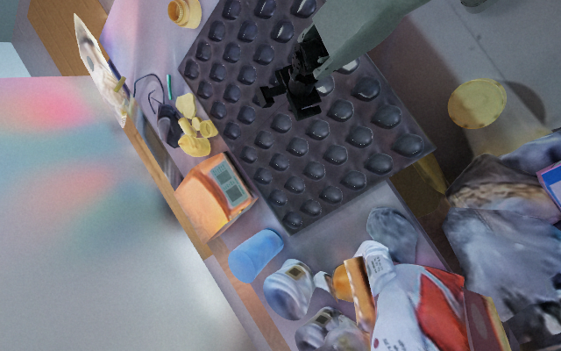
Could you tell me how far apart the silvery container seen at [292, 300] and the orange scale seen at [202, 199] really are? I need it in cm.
Roughly 52.6 cm.
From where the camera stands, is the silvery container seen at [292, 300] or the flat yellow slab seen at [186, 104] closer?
The silvery container.
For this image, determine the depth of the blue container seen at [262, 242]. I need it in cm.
Roughly 117.2 cm.
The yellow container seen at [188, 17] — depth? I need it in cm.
Roughly 113.8 cm.
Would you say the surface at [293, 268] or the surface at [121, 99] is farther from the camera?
The surface at [121, 99].
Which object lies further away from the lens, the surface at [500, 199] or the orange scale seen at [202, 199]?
The orange scale seen at [202, 199].
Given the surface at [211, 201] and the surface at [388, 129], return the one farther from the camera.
The surface at [211, 201].
